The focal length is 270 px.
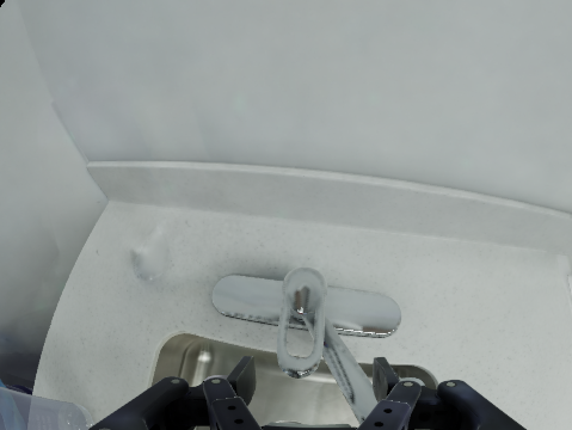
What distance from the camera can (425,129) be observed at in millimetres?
260

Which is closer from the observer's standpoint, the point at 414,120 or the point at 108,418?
the point at 108,418

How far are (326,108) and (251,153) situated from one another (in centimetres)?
12.1

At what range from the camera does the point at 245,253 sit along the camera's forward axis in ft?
1.293

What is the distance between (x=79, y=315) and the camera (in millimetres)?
341

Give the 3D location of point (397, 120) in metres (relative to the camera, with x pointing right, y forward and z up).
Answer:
(0.118, 0.261, 0.105)

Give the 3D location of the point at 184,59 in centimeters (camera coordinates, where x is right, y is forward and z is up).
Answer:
(-11.7, 25.1, 17.1)

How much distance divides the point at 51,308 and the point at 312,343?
75.5 cm

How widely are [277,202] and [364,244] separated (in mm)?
144

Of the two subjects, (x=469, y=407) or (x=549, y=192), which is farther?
(x=549, y=192)

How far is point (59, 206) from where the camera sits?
0.426 meters

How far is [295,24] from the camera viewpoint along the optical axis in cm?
20.6

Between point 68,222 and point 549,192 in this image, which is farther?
point 68,222

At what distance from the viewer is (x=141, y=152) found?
38.2 centimetres

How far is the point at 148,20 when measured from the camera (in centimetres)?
21.4

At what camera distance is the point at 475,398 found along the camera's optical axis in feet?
0.215

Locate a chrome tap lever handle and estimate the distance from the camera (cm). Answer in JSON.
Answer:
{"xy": [309, 296], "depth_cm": 24.2}

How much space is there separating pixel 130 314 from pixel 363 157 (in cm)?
39.8
